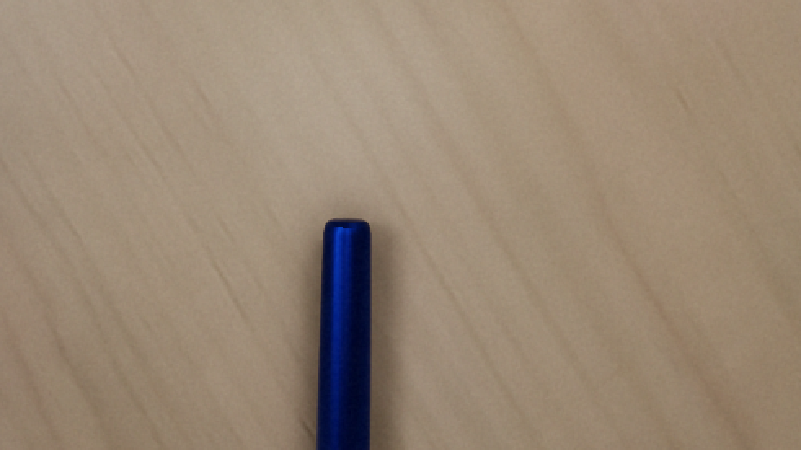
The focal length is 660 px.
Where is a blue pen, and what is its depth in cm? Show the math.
Location: (351, 268)
Edge pixels: (316, 398), (371, 399)
Size in the image = √((371 − 316)² + (399 − 398)²) = 55 px
Actual size ≈ 1.2 cm
Depth = focal length × actual size / size in the image = 660 × 1.2 / 55 = 14.4 cm
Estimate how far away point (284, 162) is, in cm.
15.2
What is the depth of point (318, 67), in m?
0.15
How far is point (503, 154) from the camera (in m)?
0.15
